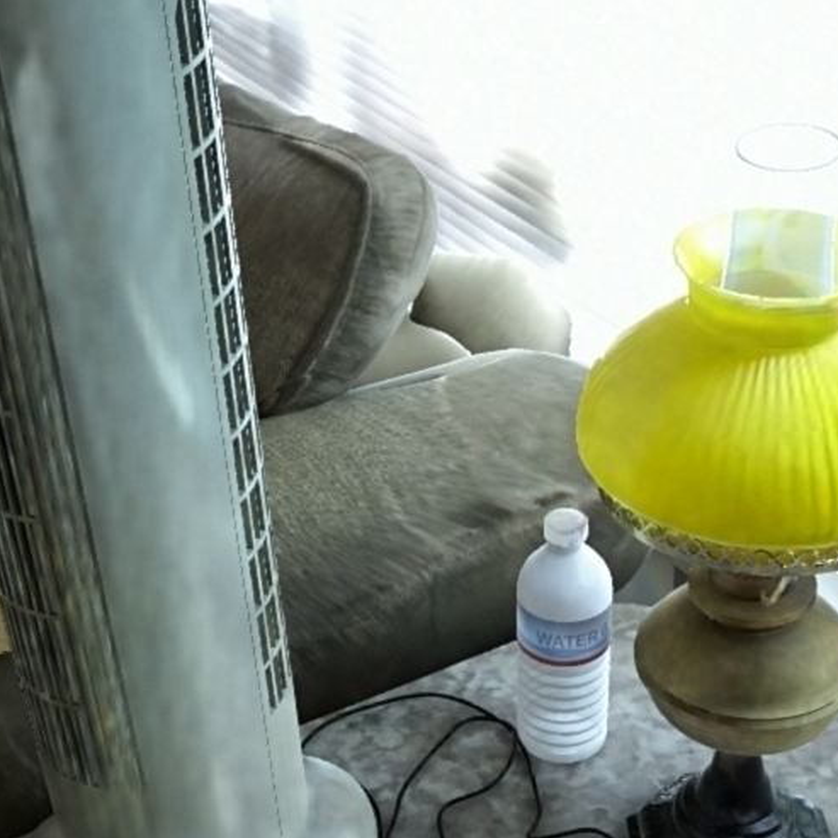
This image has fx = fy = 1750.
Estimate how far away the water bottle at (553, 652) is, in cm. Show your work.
True size: about 6.4 cm
Endpoints: (516, 652), (610, 652)
Size in the image = 610 - 516 = 94 px
Depth = focal length * true size / size in the image = 1750 * 6.4 / 94 = 119.1 cm
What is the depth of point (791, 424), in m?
0.881
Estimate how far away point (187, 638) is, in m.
0.946
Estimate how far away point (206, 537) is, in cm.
92.0
